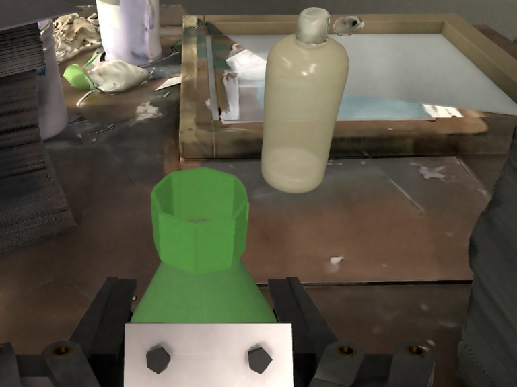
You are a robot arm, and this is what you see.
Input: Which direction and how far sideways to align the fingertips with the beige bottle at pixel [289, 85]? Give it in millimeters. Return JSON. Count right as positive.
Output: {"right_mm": 90}
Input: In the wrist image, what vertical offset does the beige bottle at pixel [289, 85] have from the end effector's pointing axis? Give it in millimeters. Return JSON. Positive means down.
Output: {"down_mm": -70}
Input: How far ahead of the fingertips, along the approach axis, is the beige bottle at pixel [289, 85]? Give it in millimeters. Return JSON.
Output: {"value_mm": 325}
